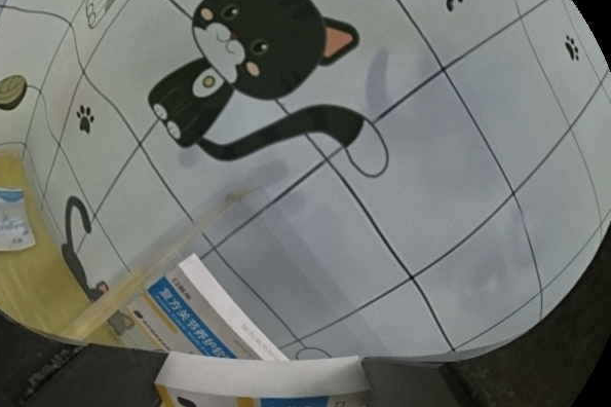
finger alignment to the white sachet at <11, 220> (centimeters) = left by 38.7, then up by 1.9
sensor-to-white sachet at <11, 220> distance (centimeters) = 19.5
